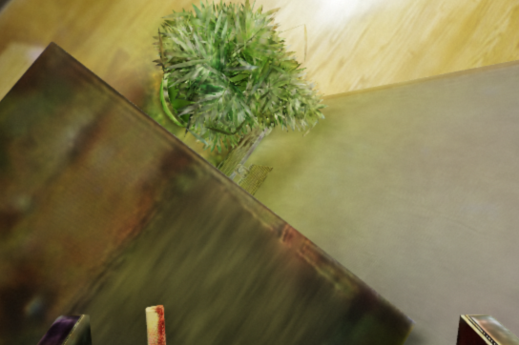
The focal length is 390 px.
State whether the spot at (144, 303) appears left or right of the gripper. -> Left.
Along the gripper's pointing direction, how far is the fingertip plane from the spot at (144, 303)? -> About 5.2 inches.
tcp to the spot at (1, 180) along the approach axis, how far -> About 4.5 inches.
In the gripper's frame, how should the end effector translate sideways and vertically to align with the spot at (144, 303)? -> Left 2.7 inches, then down 2.8 inches.
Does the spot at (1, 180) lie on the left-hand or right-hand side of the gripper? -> Left.
